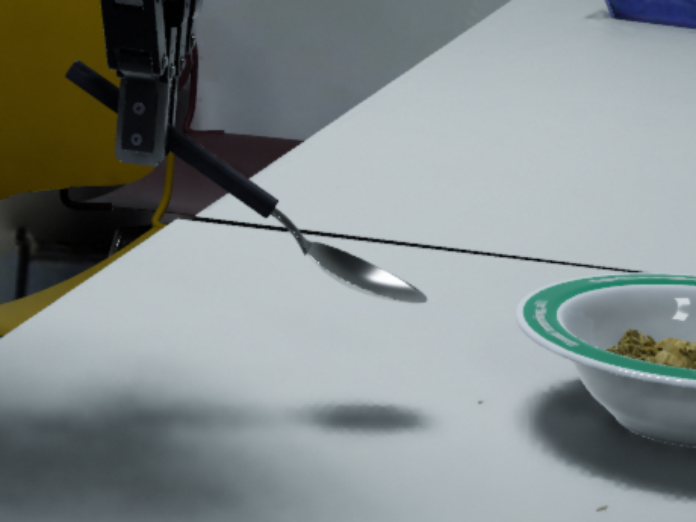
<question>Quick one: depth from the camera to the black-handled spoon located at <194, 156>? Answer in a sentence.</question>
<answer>It's roughly 0.88 metres from the lens.</answer>
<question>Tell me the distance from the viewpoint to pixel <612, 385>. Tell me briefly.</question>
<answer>0.87 metres or so.</answer>
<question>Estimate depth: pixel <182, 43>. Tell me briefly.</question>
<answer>About 0.89 metres from the camera.</answer>
